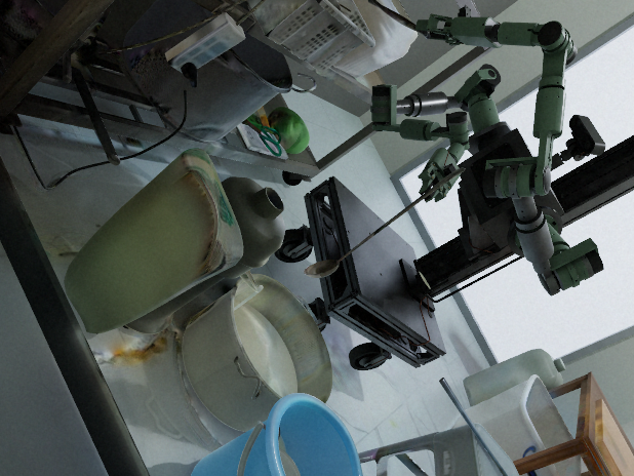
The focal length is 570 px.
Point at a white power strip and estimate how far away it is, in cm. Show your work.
Location: (206, 46)
Opposite edges: (179, 71), (232, 18)
Size in the image = sqrt((232 - 179)^2 + (71 - 18)^2) = 75 px
Actual size: about 17.8 cm
Depth = focal length * actual size / size in the image = 570 * 17.8 / 75 = 135.3 cm
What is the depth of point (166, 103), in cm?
162.0
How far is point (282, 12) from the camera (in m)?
1.322
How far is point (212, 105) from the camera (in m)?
1.636
